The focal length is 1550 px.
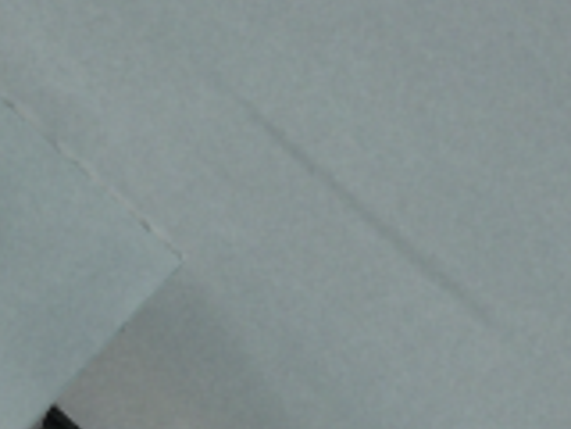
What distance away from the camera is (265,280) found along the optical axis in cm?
148.9

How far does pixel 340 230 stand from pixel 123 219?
314 mm

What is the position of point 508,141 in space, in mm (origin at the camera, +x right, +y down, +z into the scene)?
(154, -50, 1099)

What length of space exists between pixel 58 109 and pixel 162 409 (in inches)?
20.27

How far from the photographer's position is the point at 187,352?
5.682 ft

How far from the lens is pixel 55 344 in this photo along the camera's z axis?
149.8 cm

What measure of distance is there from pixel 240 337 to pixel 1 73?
0.366 meters

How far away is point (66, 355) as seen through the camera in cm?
149.7

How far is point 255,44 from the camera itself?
1.225m

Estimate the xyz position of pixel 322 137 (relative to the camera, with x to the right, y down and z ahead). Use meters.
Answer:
(0.029, -0.061, 1.253)

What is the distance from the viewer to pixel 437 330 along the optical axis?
1.344m

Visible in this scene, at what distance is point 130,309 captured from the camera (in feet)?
5.028

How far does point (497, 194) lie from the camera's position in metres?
1.151

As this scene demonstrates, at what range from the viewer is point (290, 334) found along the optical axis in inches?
60.35

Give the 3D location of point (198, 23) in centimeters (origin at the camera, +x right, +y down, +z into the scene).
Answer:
(-7.1, -15.3, 125.8)
